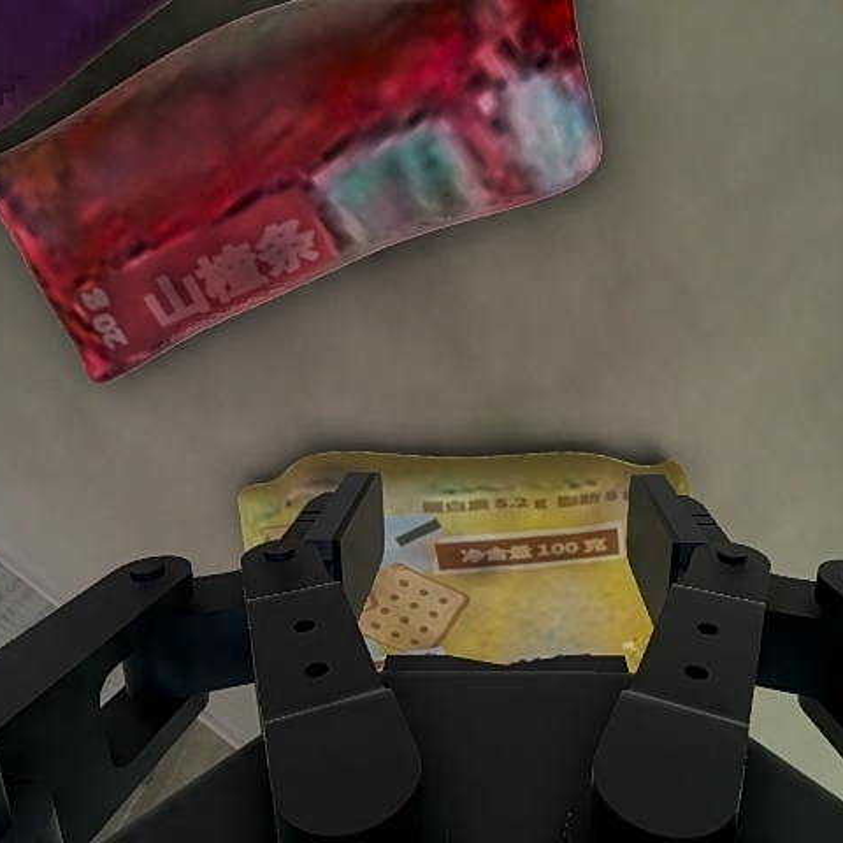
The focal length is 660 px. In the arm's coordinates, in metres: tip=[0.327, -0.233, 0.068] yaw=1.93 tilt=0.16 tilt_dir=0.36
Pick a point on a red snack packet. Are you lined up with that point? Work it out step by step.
Red snack packet: pixel (215, 132)
Spot straight below the gripper: (506, 399)
Error right in the picture ≈ -0.072 m
Error up in the picture ≈ 0.078 m
Picture right, in the arm's axes = (cos(yaw), sin(yaw)) = (cos(1.93), sin(1.93)) = (-0.352, 0.936)
Picture up, in the arm's axes = (-sin(yaw), cos(yaw)) = (-0.936, -0.352)
Move = error right · picture right + error up · picture up = -0.072 · (-0.352, 0.936) + 0.078 · (-0.936, -0.352) = (-0.048, -0.095) m
Goal = tip + move = (0.327, -0.233) + (-0.048, -0.095) = (0.279, -0.328) m
Distance to move = √((-0.048)² + (-0.095)²) = 0.106 m
Lined up (within 0.02 m)? 0.106 ≥ 0.02, so no
